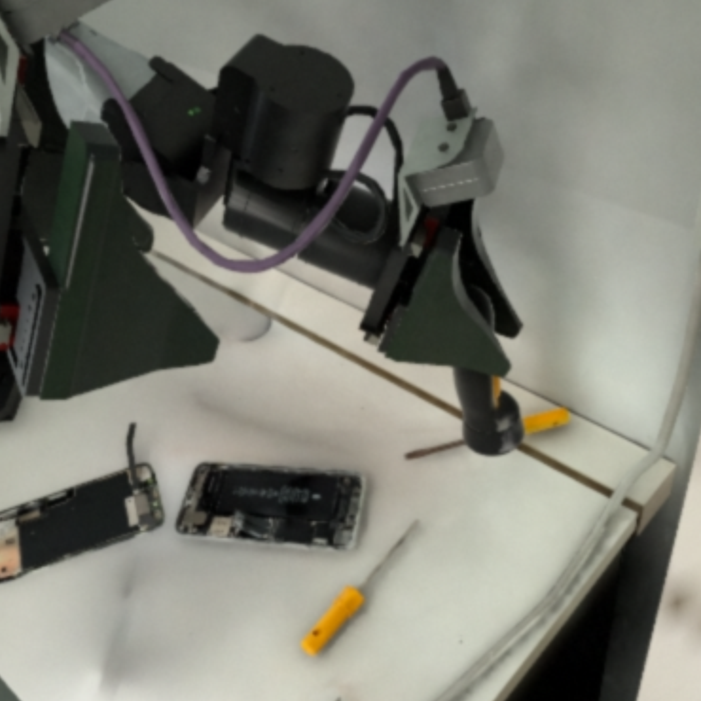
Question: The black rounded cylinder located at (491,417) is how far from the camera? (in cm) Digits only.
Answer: 63.3

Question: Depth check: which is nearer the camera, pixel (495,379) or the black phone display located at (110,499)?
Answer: pixel (495,379)

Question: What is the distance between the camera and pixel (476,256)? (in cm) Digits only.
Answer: 57.8

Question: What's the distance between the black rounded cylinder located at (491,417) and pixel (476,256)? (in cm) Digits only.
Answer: 12.3

